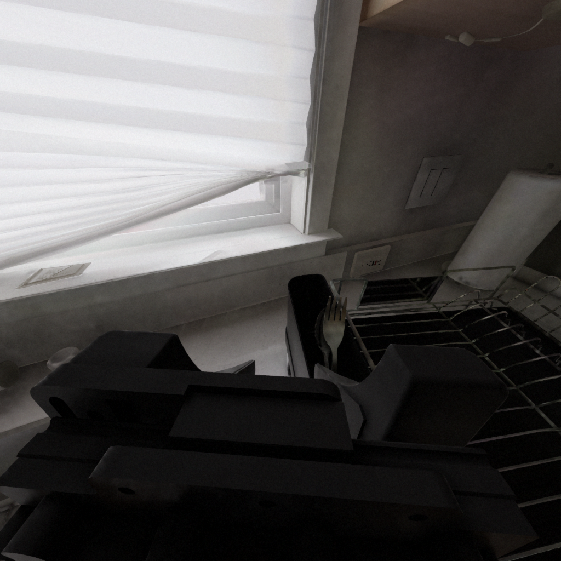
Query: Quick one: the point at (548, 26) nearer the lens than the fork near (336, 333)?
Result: No.
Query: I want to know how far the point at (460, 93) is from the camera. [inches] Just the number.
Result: 16.9
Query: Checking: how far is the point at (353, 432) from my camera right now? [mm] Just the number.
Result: 71
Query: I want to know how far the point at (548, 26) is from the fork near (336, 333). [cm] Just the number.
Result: 56.3
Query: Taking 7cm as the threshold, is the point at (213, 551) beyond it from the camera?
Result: No.
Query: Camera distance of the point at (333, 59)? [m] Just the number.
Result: 0.302
